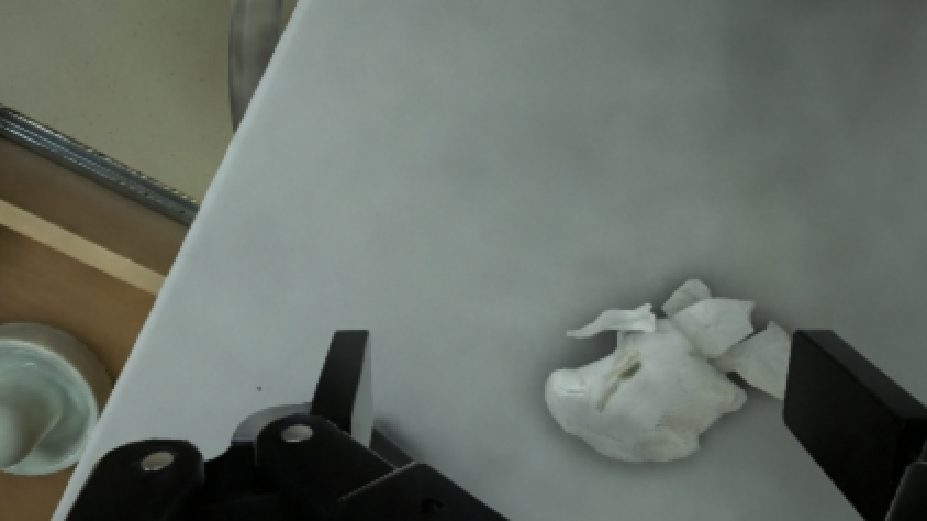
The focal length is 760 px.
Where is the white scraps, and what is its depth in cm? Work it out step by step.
Position in the image: (635, 420)
Edge pixels: (565, 429), (751, 325)
Apparent size = √((751 - 565)² + (429 - 325)²) = 213 px
Real size ≈ 8.2 cm
Depth = focal length · real size / apparent size = 760 · 8.2 / 213 = 29.3 cm
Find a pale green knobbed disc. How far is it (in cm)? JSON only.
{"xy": [38, 420], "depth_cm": 46.0}
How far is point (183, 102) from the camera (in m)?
1.14
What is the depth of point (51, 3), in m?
1.09
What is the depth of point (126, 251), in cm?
38.0
